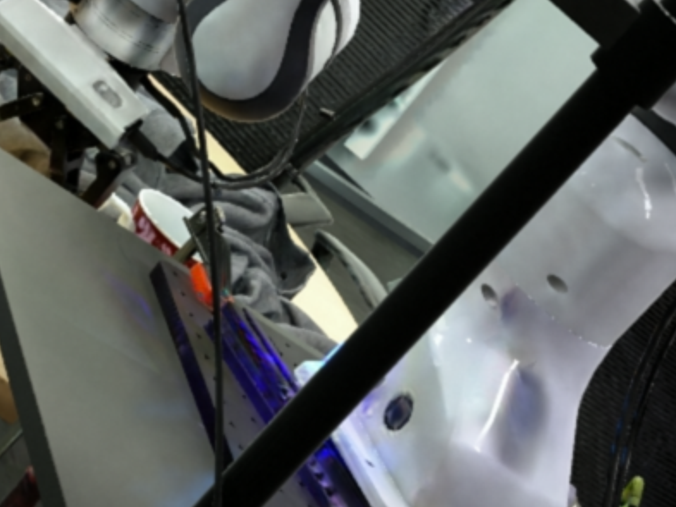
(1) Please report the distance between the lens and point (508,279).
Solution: 205 cm
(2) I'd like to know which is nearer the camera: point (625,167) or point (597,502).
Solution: point (625,167)
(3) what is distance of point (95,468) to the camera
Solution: 187 cm
